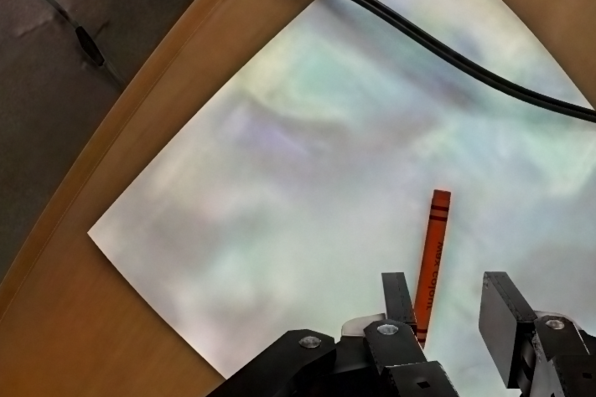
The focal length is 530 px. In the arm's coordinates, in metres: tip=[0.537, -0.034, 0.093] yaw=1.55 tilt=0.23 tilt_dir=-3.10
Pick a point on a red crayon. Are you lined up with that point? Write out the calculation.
Red crayon: pixel (422, 301)
Spot straight below the gripper: (418, 270)
Gap right in the picture ≈ 0.000 m
Gap up in the picture ≈ -0.013 m
Picture right, in the arm's axes = (cos(yaw), sin(yaw)) = (cos(1.55), sin(1.55)) = (0.021, 1.000)
Picture up, in the arm's axes = (-sin(yaw), cos(yaw)) = (-1.000, 0.021)
Move = gap right · picture right + gap up · picture up = 0.000 · (0.021, 1.000) + (-0.013) · (-1.000, 0.021) = (0.013, 0.000) m
New position = tip + move = (0.537, -0.034) + (0.013, 0.000) = (0.550, -0.034) m
Distance to move = √(0.013² + 0.000²) = 0.013 m
Lined up (within 0.02 m)? 0.013 < 0.02, so yes
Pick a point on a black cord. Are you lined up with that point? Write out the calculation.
Black cord: pixel (544, 103)
Spot straight below the gripper: (418, 270)
Gap right in the picture ≈ 0.056 m
Gap up in the picture ≈ 0.074 m
Picture right, in the arm's axes = (cos(yaw), sin(yaw)) = (cos(1.55), sin(1.55)) = (0.021, 1.000)
Picture up, in the arm's axes = (-sin(yaw), cos(yaw)) = (-1.000, 0.021)
Move = gap right · picture right + gap up · picture up = 0.056 · (0.021, 1.000) + 0.074 · (-1.000, 0.021) = (-0.073, 0.058) m
New position = tip + move = (0.537, -0.034) + (-0.073, 0.058) = (0.464, 0.024) m
Distance to move = √((-0.073)² + 0.058²) = 0.093 m
Lined up (within 0.02 m)? 0.093 ≥ 0.02, so no
